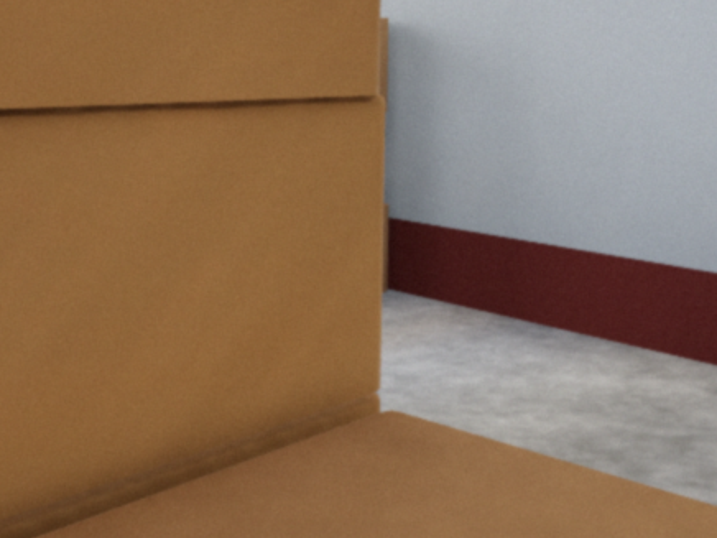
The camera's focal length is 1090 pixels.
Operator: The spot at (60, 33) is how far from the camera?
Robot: About 7.2 in
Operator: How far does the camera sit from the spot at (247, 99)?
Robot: About 8.4 in
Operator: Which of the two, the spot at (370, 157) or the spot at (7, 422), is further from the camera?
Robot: The spot at (370, 157)
